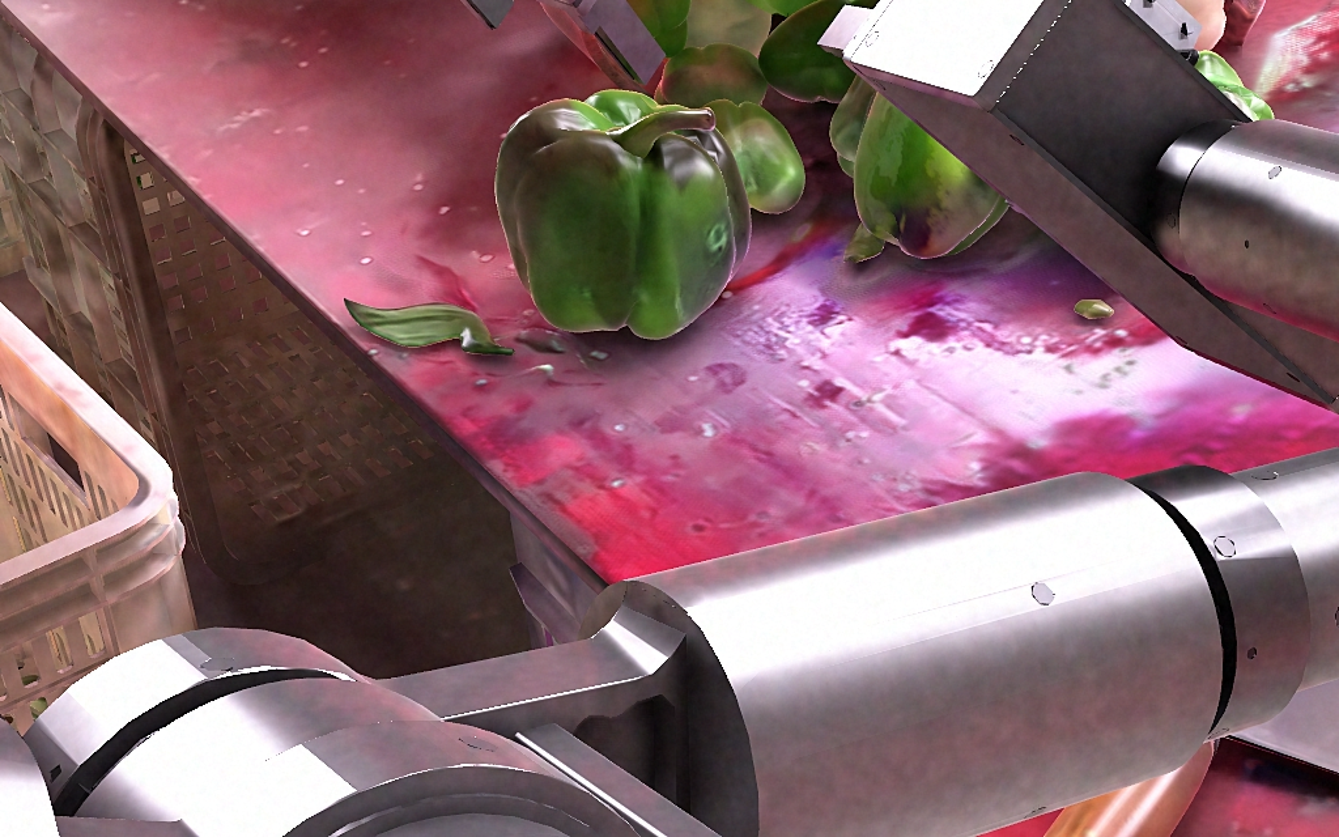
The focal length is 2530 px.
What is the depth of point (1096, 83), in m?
0.645
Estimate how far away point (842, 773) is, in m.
0.413
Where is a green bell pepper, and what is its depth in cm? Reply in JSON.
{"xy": [596, 200], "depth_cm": 104.1}
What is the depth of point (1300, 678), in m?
0.477
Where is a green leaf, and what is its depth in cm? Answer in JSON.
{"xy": [445, 324], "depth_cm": 111.3}
